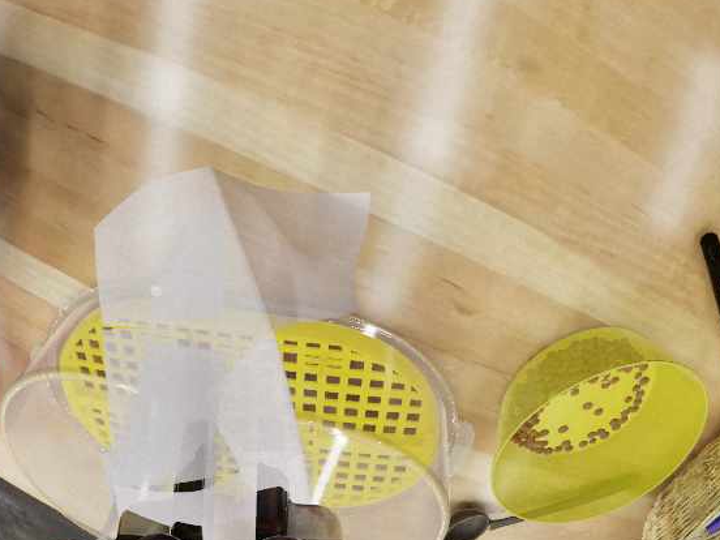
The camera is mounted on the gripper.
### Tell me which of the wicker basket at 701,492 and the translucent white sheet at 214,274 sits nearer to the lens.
the translucent white sheet

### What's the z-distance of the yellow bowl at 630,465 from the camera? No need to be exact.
26 cm

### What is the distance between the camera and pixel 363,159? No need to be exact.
21 cm

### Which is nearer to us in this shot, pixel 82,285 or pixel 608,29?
pixel 608,29

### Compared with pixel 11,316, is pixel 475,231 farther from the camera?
nope

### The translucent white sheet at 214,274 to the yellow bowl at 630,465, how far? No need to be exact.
28 cm

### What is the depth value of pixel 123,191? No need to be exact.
21 cm

